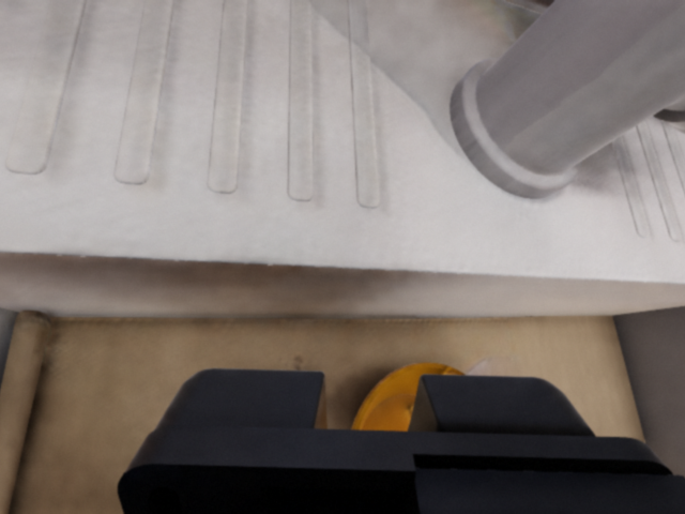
Need depth of point 587,149 from the camera. I need it in mm. -> around 101 millimeters
Depth estimate for point 330,200, please. I need it in mm. -> around 94 millimeters
How far does point 432,100 lie from the point of view of this shot? I need it in mm. -> around 116 millimeters
What's the depth of point 661,276 in this frame? I need it in mm. -> around 130 millimeters
Say the depth of point 436,97. I need it in mm. -> around 117 millimeters
